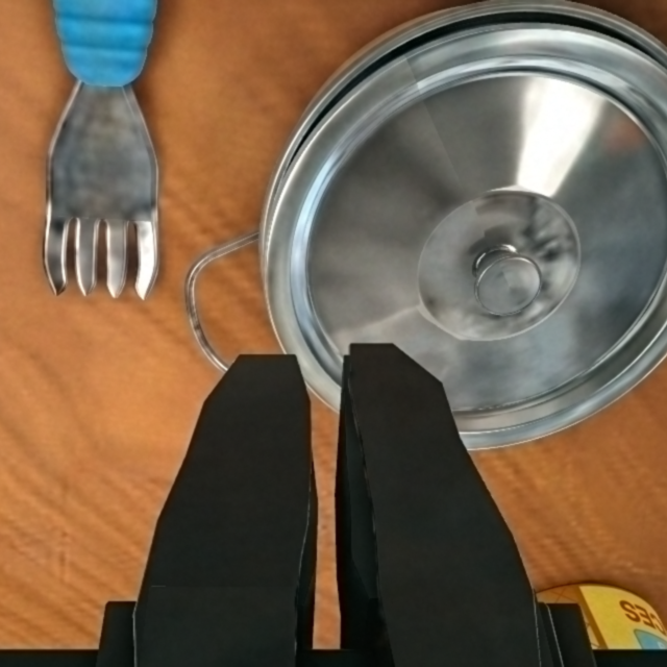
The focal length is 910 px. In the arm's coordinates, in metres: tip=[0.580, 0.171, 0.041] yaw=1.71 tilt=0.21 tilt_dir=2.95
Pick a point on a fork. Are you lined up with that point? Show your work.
Fork: at (79, 167)
Where the gripper would land: (282, 204)
Error right in the image ~ -0.044 m
Error up in the image ~ -0.001 m
Image right, in the arm's axes = (cos(yaw), sin(yaw)) = (cos(1.71), sin(1.71)) = (-0.139, 0.990)
Image up, in the arm's axes = (-sin(yaw), cos(yaw)) = (-0.990, -0.139)
Move = error right * image right + error up * image up = -0.044 * (-0.139, 0.990) + (-0.001) * (-0.990, -0.139) = (0.007, -0.043) m
Target = tip + move = (0.580, 0.171) + (0.007, -0.043) = (0.587, 0.128) m
Length of the move = sqrt(0.007**2 + (-0.043)**2) = 0.044 m
Lined up (within 0.02 m)? 0.044 >= 0.02, so no
